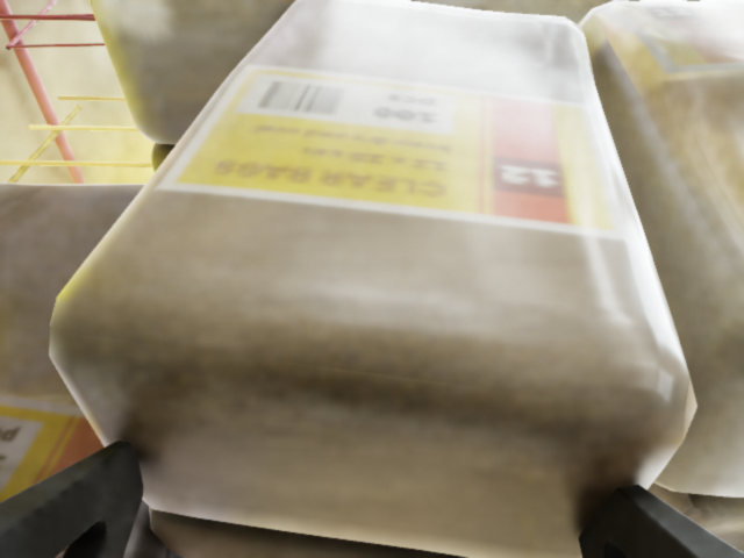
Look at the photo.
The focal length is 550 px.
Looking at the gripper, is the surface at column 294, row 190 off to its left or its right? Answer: left
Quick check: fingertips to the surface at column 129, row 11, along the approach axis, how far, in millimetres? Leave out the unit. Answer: 156
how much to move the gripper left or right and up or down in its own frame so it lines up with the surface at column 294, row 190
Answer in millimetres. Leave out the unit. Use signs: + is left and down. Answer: [+14, -51]
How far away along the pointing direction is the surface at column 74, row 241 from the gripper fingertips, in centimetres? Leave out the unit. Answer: 11.3
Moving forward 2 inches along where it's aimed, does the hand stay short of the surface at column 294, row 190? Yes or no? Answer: no
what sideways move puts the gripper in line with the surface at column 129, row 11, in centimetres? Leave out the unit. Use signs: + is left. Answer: +9.7
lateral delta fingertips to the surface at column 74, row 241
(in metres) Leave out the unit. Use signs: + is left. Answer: +0.114
